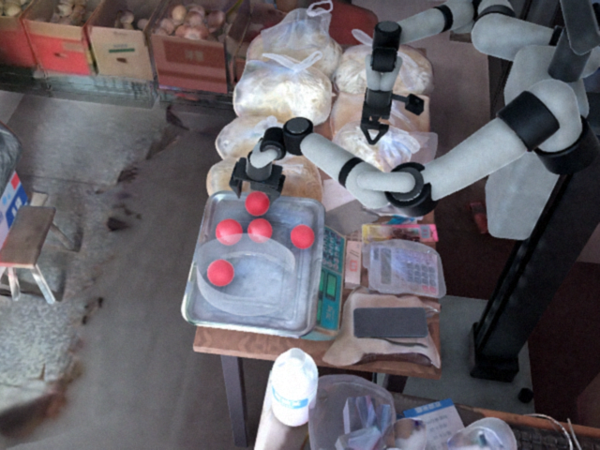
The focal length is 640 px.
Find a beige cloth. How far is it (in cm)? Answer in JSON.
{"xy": [407, 351], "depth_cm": 137.3}
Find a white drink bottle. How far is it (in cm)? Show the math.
Location: (304, 380)
Edge pixels: (271, 389), (316, 389)
Apparent span = 316 - 271 = 45 px
Real span ≈ 8.1 cm
Depth = focal length · real span / apparent span = 640 · 8.1 / 45 = 115.2 cm
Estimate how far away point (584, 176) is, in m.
1.315
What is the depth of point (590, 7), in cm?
107.9
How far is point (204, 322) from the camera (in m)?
1.359
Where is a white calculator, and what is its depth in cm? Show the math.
Location: (391, 267)
Edge pixels: (362, 263), (442, 270)
Apparent span = √((442 - 362)² + (270 - 263)²) = 80 px
Real span ≈ 19.4 cm
Depth = focal length · real span / apparent span = 640 · 19.4 / 80 = 155.2 cm
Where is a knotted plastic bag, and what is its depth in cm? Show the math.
Location: (309, 94)
Edge pixels: (234, 88), (331, 88)
Apparent span = 331 - 234 = 97 px
Real span ≈ 28.8 cm
Depth = focal length · real span / apparent span = 640 · 28.8 / 97 = 190.0 cm
